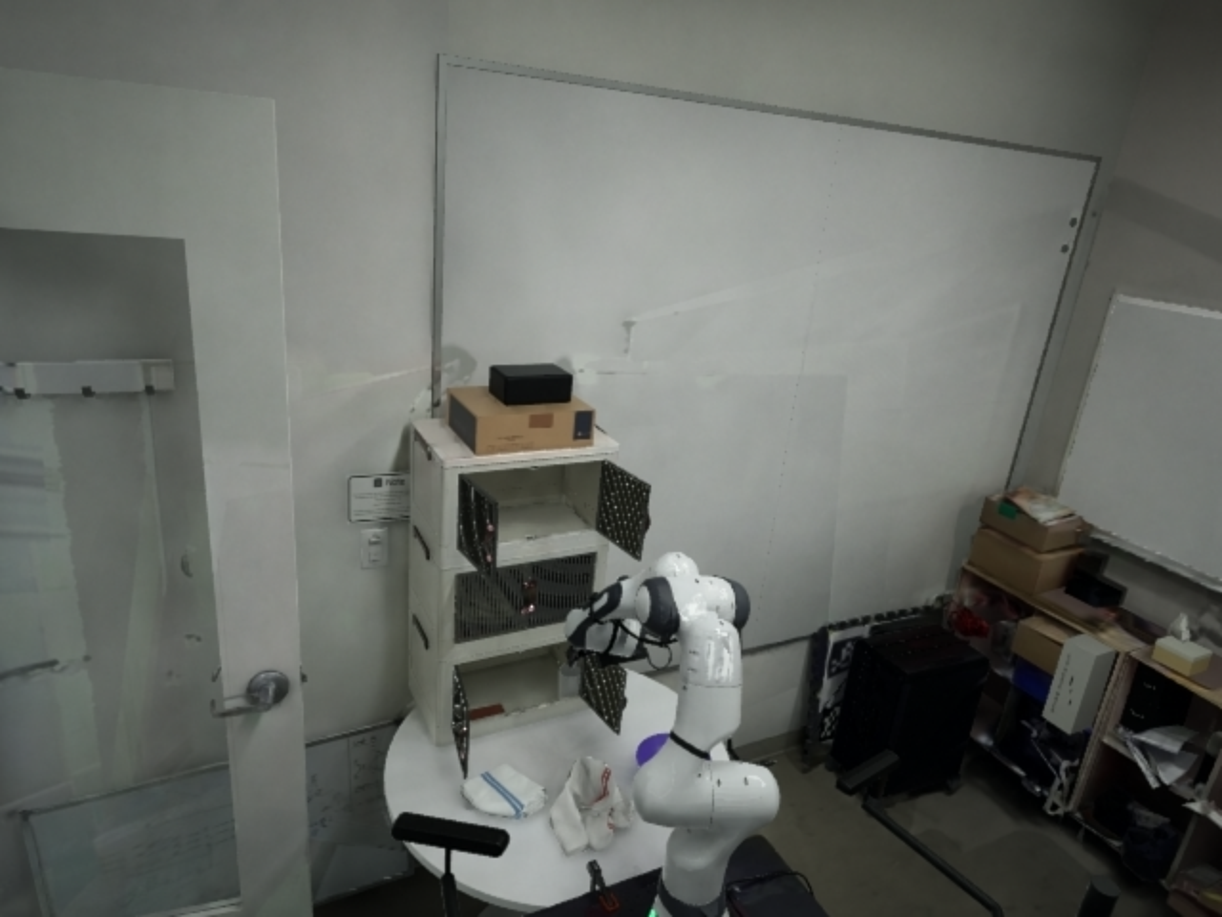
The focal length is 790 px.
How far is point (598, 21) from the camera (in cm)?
195.3
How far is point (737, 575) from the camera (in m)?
2.82
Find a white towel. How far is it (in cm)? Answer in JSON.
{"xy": [491, 788], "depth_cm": 192.4}
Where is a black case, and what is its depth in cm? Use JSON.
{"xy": [539, 381], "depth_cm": 192.6}
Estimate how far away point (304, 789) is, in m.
1.99
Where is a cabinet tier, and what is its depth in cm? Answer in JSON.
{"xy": [560, 503], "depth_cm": 233.2}
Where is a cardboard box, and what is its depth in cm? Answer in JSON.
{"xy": [497, 428], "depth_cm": 185.3}
